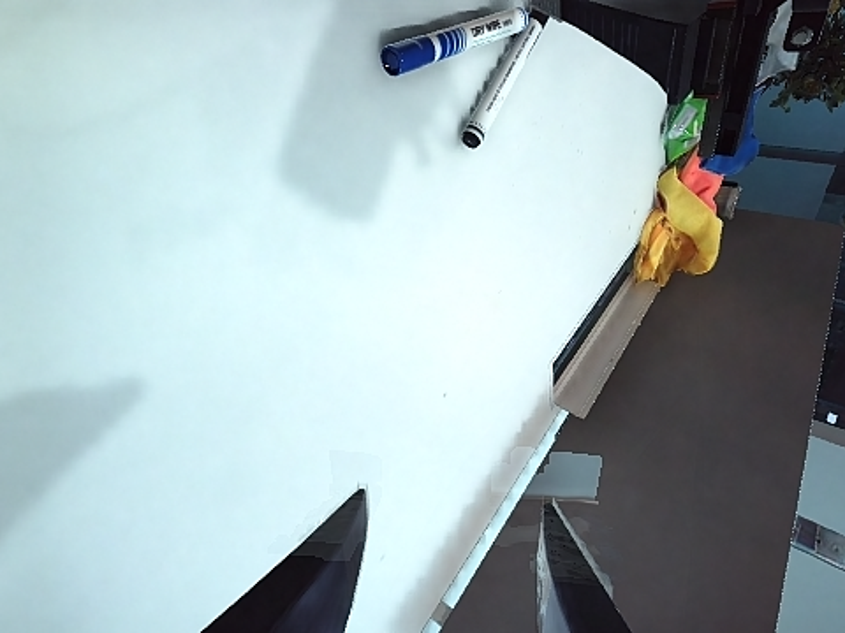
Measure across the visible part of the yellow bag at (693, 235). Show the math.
Actual span ≈ 14.2 cm
Endpoints: (646, 221), (719, 244)
Apparent span = √((719 - 646)² + (244 - 221)²) = 77 px
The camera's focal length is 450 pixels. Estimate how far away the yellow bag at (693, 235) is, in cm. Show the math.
Distance from the camera = focal length × actual span / apparent span = 450 × 14.2 / 77 = 83.0 cm
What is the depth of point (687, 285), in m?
0.935
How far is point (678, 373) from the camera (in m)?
0.768
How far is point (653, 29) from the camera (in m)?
0.164
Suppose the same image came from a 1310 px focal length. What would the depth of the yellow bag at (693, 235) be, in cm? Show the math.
Distance from the camera = focal length × actual span / apparent span = 1310 × 14.2 / 77 = 241.6 cm
